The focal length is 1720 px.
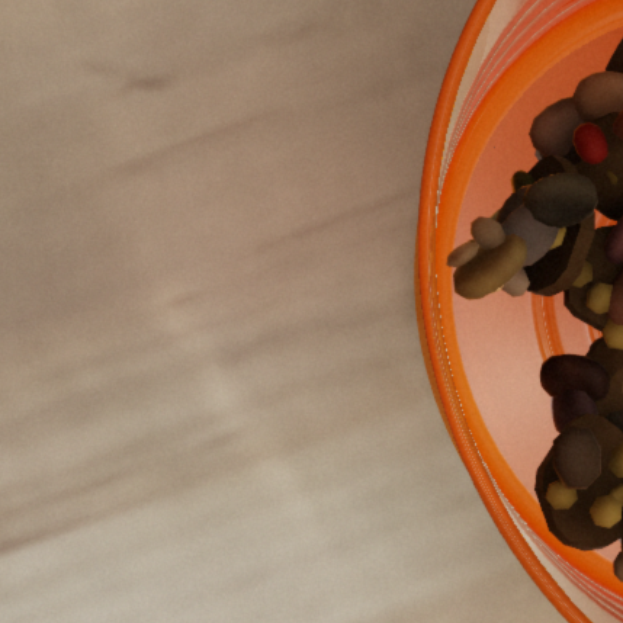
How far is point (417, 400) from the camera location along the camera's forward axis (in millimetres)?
242

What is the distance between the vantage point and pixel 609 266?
0.236 metres

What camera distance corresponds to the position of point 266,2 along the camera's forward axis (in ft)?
0.796

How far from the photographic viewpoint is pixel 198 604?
23.4 centimetres

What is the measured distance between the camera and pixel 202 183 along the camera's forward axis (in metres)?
0.239

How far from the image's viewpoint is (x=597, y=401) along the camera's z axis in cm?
23.7

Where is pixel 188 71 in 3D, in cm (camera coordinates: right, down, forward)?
(-1.7, -3.3, 24.0)

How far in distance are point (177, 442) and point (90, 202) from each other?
0.035 meters

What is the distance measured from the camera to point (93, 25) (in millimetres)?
238

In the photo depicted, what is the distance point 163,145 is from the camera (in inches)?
9.39

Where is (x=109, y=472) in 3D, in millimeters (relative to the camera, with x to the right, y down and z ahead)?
(-28, 22, 234)

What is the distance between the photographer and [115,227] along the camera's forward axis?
237mm

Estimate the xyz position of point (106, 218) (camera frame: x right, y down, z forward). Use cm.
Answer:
(-2.8, -1.3, 23.6)
